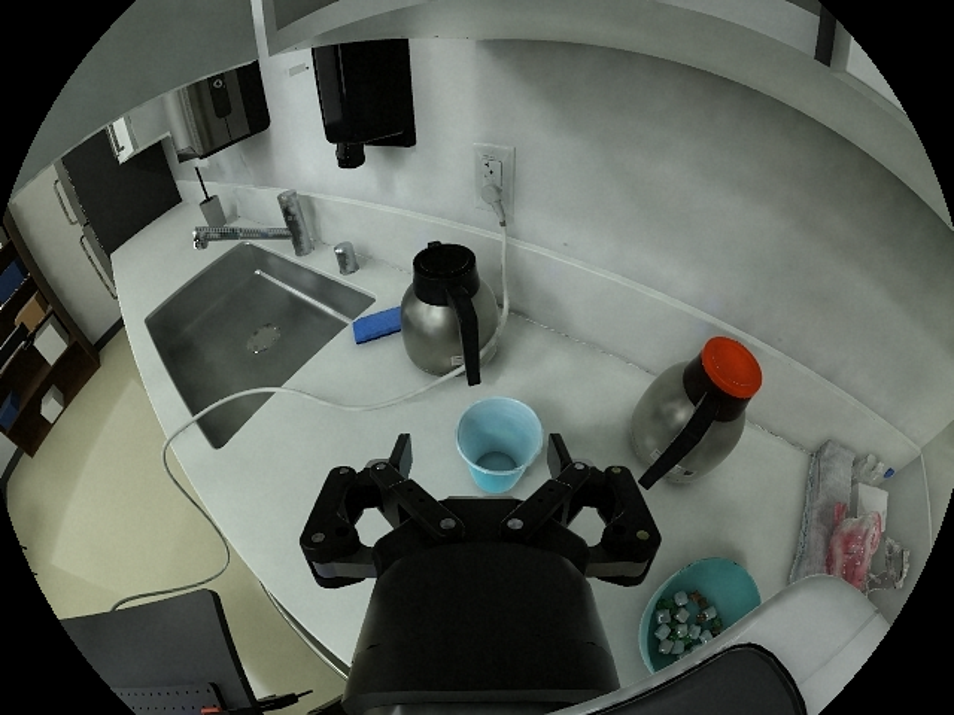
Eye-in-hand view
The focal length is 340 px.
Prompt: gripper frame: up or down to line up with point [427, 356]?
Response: down

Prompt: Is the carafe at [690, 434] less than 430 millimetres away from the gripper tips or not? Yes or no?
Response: yes

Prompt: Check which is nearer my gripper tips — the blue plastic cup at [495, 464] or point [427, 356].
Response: the blue plastic cup at [495, 464]

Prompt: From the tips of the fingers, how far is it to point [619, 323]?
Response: about 396 millimetres

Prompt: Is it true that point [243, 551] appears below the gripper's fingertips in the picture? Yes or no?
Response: yes

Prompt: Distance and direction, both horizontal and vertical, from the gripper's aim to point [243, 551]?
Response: 331 millimetres left, 247 millimetres down

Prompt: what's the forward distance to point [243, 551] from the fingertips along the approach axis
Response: about 66 millimetres

